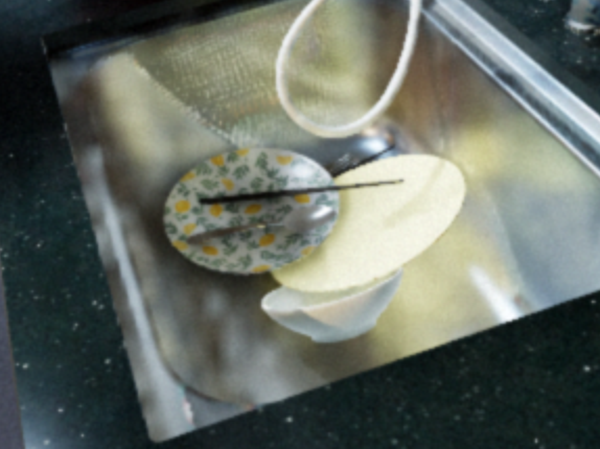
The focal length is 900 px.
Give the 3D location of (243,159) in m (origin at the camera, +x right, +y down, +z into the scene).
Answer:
(-0.069, -0.079, 1.088)

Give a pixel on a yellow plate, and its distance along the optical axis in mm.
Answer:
[414, 205], 965 mm

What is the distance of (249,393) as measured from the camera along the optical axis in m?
0.858

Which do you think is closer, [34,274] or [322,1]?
[34,274]

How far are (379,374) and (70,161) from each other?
1.176 feet

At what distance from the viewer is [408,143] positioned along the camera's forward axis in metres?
1.076

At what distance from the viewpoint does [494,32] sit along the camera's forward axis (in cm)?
89.3

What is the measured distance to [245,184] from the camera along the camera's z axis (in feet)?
3.512

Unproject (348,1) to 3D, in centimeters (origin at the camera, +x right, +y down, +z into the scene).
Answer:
(5.5, -25.9, 104.1)

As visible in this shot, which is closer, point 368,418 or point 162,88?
point 368,418

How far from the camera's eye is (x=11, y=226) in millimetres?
714

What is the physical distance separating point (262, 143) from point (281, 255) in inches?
7.37

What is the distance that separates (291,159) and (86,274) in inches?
18.05

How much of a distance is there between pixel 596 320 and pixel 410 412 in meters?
0.136

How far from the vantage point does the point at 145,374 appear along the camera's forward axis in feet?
2.041

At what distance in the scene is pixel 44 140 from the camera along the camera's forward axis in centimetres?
80.2

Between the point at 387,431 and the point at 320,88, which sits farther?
the point at 320,88

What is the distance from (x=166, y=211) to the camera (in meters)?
1.027
